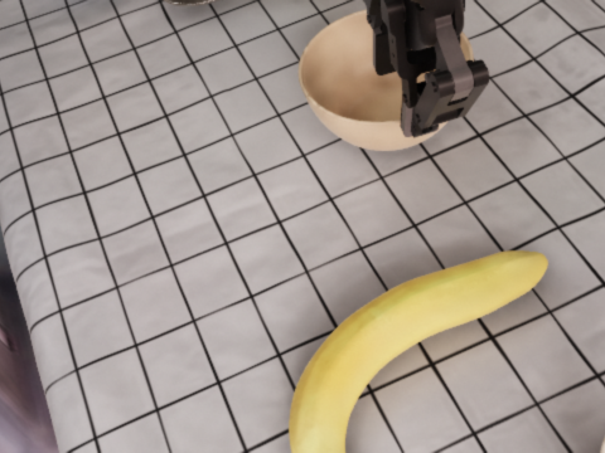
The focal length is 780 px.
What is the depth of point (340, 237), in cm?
51.4
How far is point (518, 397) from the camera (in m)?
0.429
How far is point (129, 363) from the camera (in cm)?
47.6
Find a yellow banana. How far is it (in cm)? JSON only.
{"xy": [356, 351], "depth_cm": 42.7}
